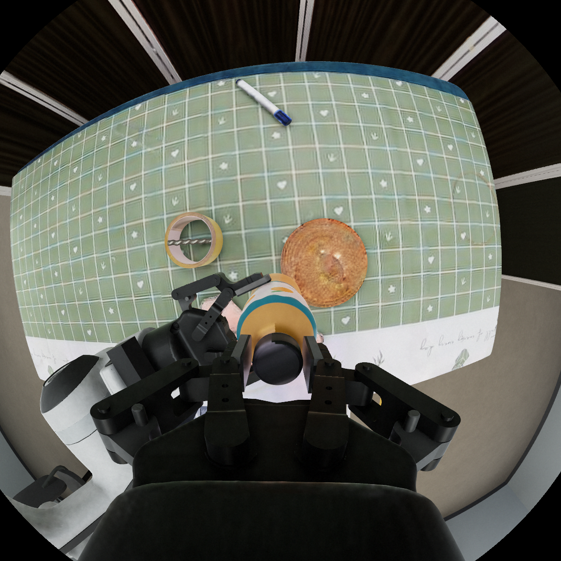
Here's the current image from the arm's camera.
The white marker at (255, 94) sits 34.6 centimetres from the camera.
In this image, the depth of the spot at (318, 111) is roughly 36.7 centimetres.
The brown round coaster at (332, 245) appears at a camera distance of 39.6 centimetres.
